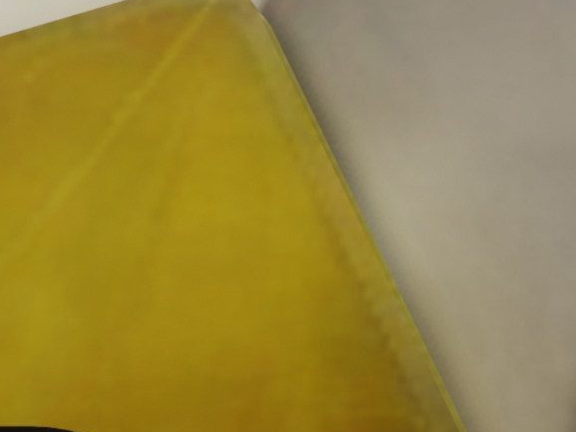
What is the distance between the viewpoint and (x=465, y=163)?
13.5 centimetres

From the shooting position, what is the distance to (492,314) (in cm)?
13.0

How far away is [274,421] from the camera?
10.1 cm

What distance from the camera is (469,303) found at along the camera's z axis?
0.130 meters

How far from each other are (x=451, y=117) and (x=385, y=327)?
0.050m

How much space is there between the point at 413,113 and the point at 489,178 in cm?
1.8

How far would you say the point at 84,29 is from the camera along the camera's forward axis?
11.6cm

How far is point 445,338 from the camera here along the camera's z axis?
0.423 ft

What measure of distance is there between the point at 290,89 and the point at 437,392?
0.164 ft

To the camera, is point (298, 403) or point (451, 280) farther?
point (451, 280)

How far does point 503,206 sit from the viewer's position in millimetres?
134

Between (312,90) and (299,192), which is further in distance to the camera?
(312,90)

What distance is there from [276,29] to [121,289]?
0.205ft

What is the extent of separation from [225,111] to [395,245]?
41 mm

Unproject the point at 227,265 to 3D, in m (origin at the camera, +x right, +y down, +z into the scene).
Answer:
(-0.009, 0.007, 0.106)

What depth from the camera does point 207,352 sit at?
0.104m

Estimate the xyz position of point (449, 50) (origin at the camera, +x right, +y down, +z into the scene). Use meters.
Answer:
(0.031, -0.032, 0.140)

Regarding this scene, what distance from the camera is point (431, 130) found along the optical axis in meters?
0.136

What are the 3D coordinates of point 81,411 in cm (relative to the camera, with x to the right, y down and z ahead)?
(-2.9, 2.8, 10.2)

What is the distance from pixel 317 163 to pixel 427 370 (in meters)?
0.034

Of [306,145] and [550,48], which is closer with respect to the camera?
[306,145]
